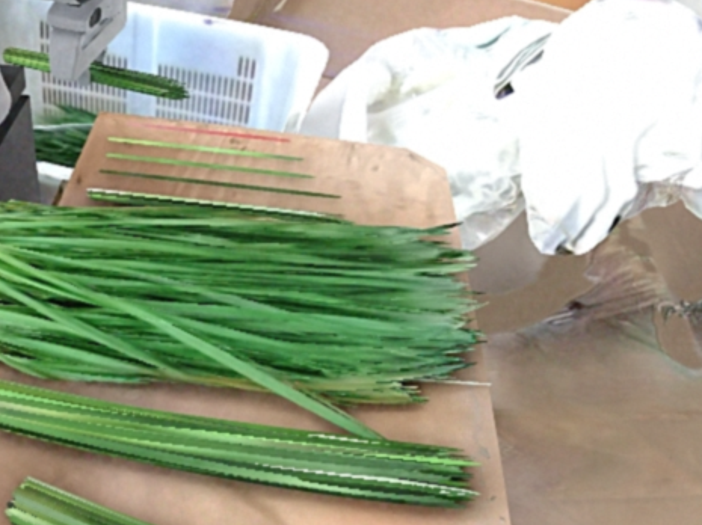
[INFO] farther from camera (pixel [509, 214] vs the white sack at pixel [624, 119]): pixel [509, 214]
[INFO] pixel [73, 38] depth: 91.7 centimetres
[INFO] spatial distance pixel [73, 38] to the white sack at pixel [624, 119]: 74.5 centimetres
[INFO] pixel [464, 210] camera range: 112.0 centimetres
